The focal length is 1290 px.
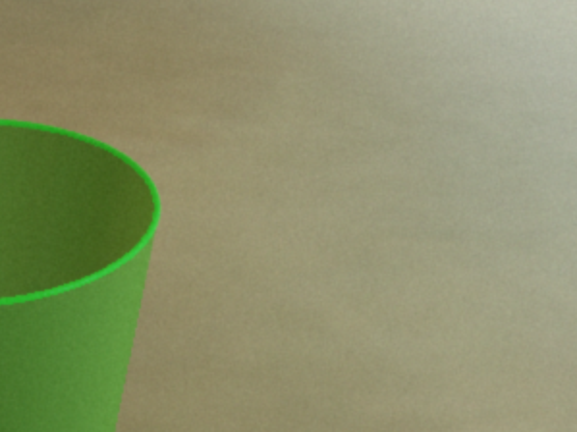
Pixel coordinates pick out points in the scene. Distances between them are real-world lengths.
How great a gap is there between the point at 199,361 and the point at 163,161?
121 millimetres

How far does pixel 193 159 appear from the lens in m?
0.468

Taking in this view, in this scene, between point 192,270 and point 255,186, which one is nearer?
point 192,270

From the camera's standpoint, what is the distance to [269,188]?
1.488 ft

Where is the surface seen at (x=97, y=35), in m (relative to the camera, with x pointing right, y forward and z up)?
(-0.082, 0.561, 0.078)

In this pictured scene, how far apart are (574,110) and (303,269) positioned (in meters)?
0.182

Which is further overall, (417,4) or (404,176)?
(417,4)

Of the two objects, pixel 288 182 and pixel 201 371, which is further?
pixel 288 182

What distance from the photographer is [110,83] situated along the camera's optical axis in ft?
1.700

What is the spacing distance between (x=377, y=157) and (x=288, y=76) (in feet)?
0.252

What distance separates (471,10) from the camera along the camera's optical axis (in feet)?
2.076

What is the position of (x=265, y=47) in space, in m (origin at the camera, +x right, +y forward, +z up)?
(-0.010, 0.567, 0.074)

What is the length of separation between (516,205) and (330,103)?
0.099 meters

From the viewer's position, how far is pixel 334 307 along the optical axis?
1.282 feet

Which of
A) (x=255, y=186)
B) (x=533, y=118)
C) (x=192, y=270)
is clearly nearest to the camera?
(x=192, y=270)

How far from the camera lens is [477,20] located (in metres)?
0.621

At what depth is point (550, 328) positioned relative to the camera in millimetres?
390

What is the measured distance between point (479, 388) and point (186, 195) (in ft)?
0.437

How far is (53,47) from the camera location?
54.5cm

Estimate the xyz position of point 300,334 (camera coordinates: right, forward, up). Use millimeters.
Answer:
(3, 377, -35)

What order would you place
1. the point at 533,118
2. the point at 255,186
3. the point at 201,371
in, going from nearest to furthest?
the point at 201,371 → the point at 255,186 → the point at 533,118

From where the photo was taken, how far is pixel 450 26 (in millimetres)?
611
